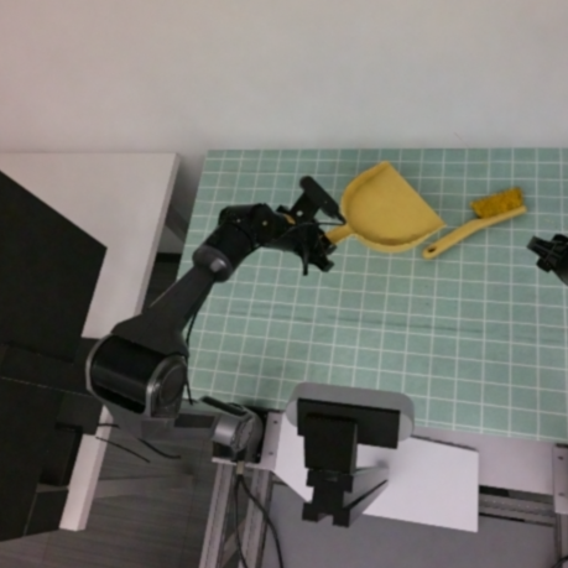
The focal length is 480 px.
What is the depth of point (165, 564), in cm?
157.3
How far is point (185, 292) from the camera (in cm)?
56.7
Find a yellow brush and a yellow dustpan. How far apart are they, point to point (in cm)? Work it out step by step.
Yellow brush: at (490, 208), depth ≈ 97.6 cm
Yellow dustpan: at (378, 212), depth ≈ 93.0 cm
Gap in the image plane ≈ 23.6 cm
Depth gap = 97.6 − 93.0 = 4.6 cm
Total distance = √(gap in the image plane² + depth gap²) = √(23.6² + 4.6²) = 24.0 cm
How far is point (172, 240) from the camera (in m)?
1.774
